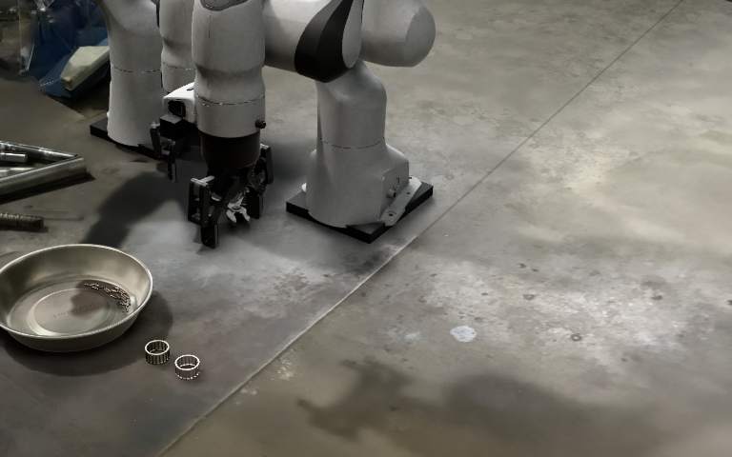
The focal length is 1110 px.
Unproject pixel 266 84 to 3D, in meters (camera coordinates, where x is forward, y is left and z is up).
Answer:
(2.330, 0.209, 0.302)

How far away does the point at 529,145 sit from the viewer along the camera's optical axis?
7.051 ft

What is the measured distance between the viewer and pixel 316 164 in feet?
5.993

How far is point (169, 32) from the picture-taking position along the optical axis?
5.462 ft

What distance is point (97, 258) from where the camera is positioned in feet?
5.551

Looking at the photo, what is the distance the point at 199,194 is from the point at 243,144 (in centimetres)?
8.3

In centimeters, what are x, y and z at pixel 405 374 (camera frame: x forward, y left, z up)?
(154.0, -5.5, -20.3)

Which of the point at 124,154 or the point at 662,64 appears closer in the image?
the point at 124,154

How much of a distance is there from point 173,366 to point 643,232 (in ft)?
2.756

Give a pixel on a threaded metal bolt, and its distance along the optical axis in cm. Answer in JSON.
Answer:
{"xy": [31, 222], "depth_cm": 180.0}

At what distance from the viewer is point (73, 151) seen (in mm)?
2040

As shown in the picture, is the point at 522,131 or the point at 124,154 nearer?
the point at 124,154

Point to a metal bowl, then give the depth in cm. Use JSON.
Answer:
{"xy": [50, 323], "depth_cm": 158.9}

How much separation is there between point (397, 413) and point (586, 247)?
53.9cm

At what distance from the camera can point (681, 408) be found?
1506mm

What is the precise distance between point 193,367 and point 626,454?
1.933 ft

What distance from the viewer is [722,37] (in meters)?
2.680

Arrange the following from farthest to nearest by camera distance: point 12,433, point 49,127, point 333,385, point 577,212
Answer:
point 49,127
point 577,212
point 333,385
point 12,433

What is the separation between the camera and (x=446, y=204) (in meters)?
1.942
